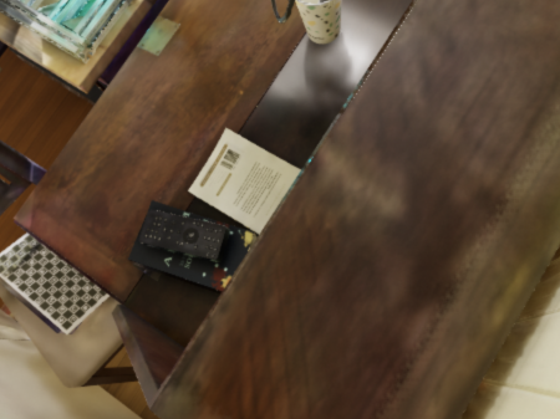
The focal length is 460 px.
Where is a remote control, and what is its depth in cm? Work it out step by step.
Location: (158, 231)
Opposite edges: (143, 225), (226, 245)
Size in the image = √((226 − 143)² + (245 − 225)²) = 85 px
Physical size ≈ 14.4 cm
Depth = focal length × physical size ÷ size in the image = 460 × 14.4 ÷ 85 = 77.9 cm
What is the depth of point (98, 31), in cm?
97.1
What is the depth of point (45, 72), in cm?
168.3
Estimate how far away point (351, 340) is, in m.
0.464
